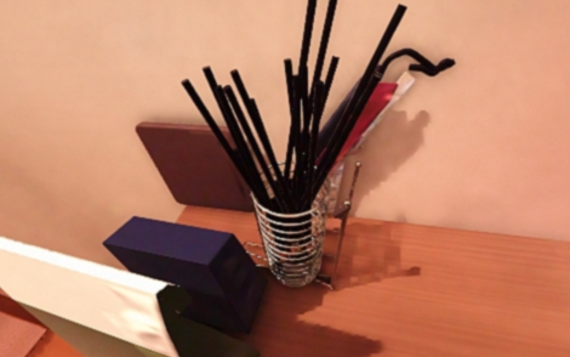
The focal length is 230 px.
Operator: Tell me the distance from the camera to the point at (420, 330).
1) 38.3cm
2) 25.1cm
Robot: 2
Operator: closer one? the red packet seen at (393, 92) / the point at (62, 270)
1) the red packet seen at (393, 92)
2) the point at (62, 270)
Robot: 2
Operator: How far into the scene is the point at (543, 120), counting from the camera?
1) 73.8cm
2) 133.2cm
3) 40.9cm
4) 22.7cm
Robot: 4
